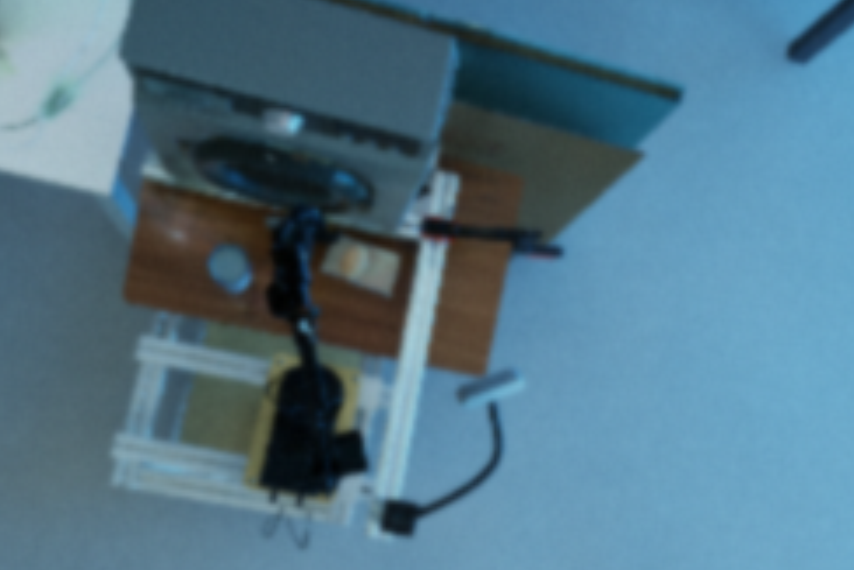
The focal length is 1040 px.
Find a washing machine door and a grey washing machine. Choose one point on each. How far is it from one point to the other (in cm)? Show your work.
Washing machine door: at (243, 173), depth ~ 154.2 cm
Grey washing machine: at (355, 85), depth ~ 130.3 cm
Gap in the image plane ~ 22.6 cm
Depth gap = 154.2 - 130.3 = 23.9 cm
Total distance = sqrt(gap in the image plane**2 + depth gap**2) = sqrt(22.6**2 + 23.9**2) = 32.9 cm
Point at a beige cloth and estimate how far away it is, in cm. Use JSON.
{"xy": [386, 267], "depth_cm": 177.1}
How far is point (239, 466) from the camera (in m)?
1.658
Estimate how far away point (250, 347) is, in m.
2.287
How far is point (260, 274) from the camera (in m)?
1.723
